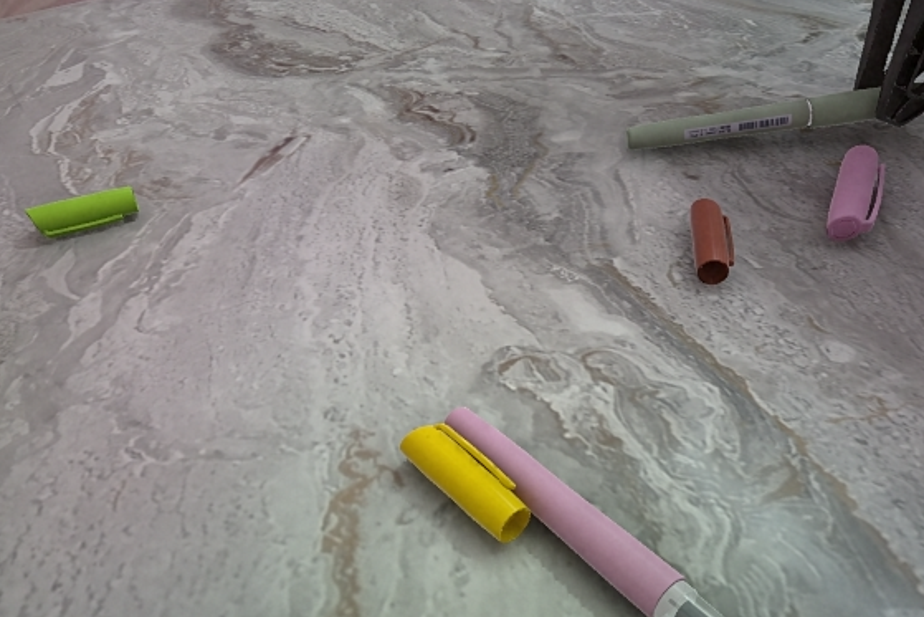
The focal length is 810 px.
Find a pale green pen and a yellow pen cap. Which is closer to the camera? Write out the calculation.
Pale green pen: pixel (772, 113), depth ≈ 35.5 cm
Yellow pen cap: pixel (442, 452), depth ≈ 21.5 cm
Depths: 21.5 < 35.5
Closer: yellow pen cap
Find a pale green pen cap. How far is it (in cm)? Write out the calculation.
Pixel: (862, 103)
Opposite edges: (811, 112), (877, 103)
Size in pixels = √((877 - 811)² + (112 - 103)²) = 67 px
True size ≈ 2.8 cm
Depth = focal length · true size / size in pixels = 810 · 2.8 / 67 = 33.9 cm
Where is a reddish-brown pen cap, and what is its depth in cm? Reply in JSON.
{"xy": [719, 235], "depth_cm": 28.8}
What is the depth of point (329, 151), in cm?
38.2
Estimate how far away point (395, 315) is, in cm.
28.3
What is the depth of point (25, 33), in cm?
53.7
